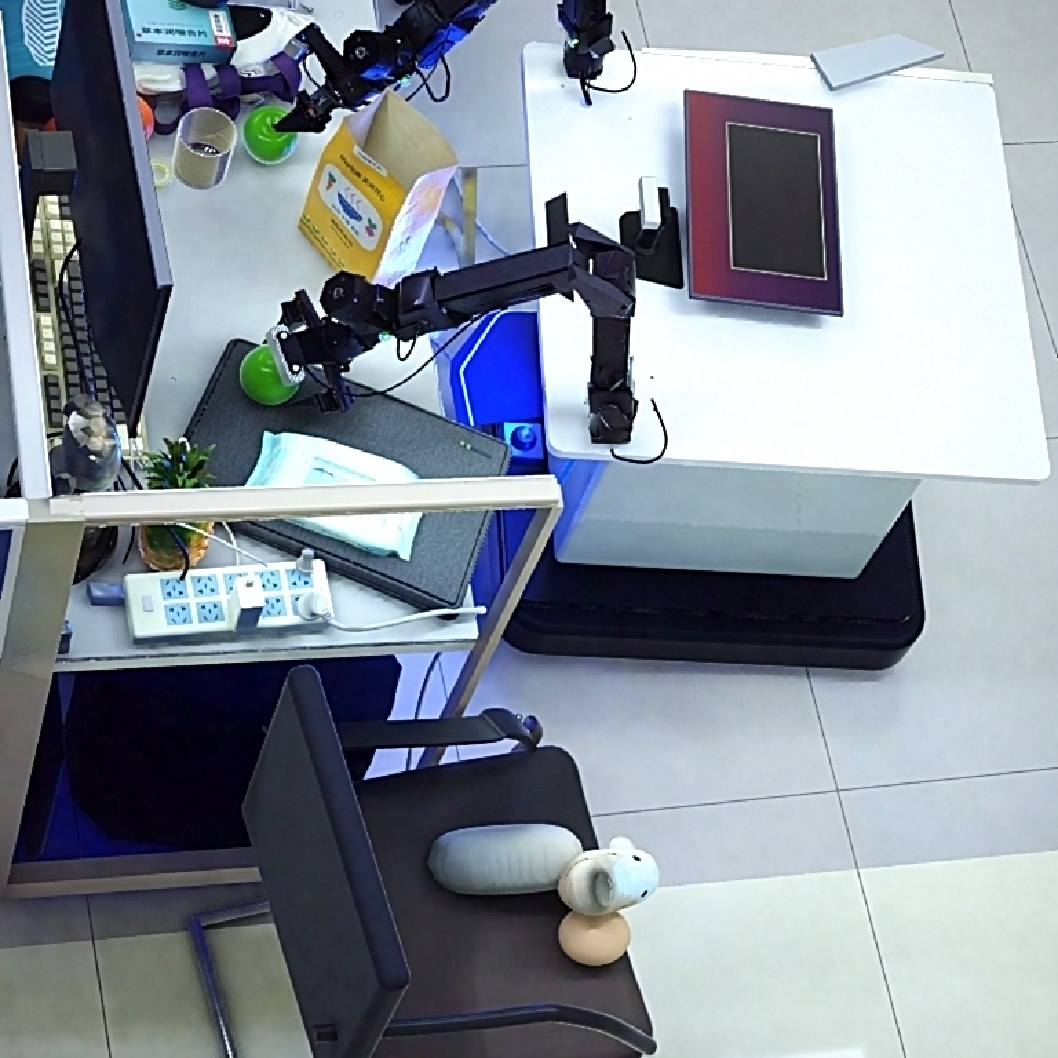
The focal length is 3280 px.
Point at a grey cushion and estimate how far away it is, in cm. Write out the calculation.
Position in the image: (456, 867)
Opposite edges: (428, 863), (578, 855)
Span in the image = sqrt((578 - 428)^2 + (863 - 855)^2) = 150 px
Physical span: about 20.6 cm
Depth = focal length * physical span / span in the image = 3280 * 20.6 / 150 = 450.5 cm
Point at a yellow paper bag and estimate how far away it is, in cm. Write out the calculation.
Position in the image: (367, 166)
Opposite edges: (319, 161), (437, 211)
Span in the image = sqrt((437 - 319)^2 + (211 - 161)^2) = 128 px
Physical span: about 17.1 cm
Depth = focal length * physical span / span in the image = 3280 * 17.1 / 128 = 438.2 cm
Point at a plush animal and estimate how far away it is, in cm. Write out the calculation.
Position in the image: (583, 878)
Opposite edges: (571, 957), (629, 839)
Span in the image = sqrt((629 - 571)^2 + (957 - 839)^2) = 131 px
Physical span: about 18.1 cm
Depth = focal length * physical span / span in the image = 3280 * 18.1 / 131 = 453.2 cm
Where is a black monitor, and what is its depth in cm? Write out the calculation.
Position in the image: (119, 197)
Opposite edges: (57, 45), (131, 437)
Span in the image = sqrt((131 - 57)^2 + (437 - 45)^2) = 399 px
Physical span: about 51.8 cm
Depth = focal length * physical span / span in the image = 3280 * 51.8 / 399 = 425.8 cm
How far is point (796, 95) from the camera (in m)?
4.832
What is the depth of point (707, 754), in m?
5.129
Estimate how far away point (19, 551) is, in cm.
378.8
